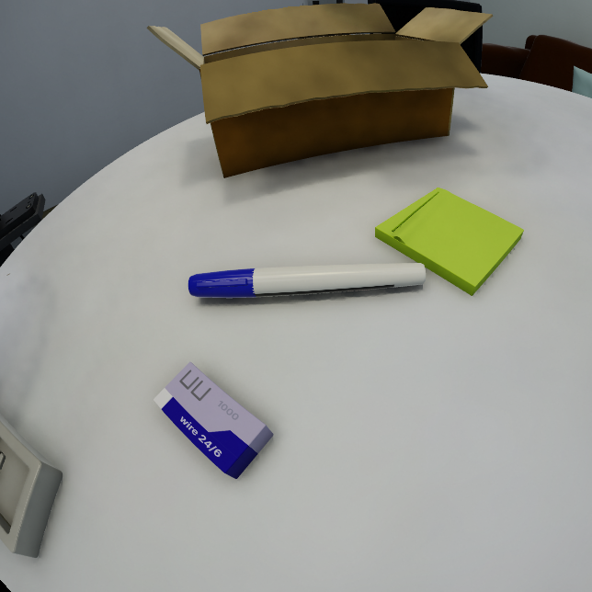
The depth of the brown cardboard box at (252, 127) exceeds that of the grey plastic tray at (45, 465) by 15.0 cm.
The depth of pixel (318, 0) exceeds that of pixel (472, 560) by 28.1 cm.
The depth of pixel (503, 239) exceeds that of the small staple box at (213, 426) by 5.1 cm.
The depth of pixel (394, 193) exceeds that of the white marker at (349, 273) by 7.1 cm.
The depth of pixel (222, 360) exceeds that of pixel (500, 424) by 5.0 cm.
Looking through the camera, pixel (344, 302) is about 18.1 cm away.
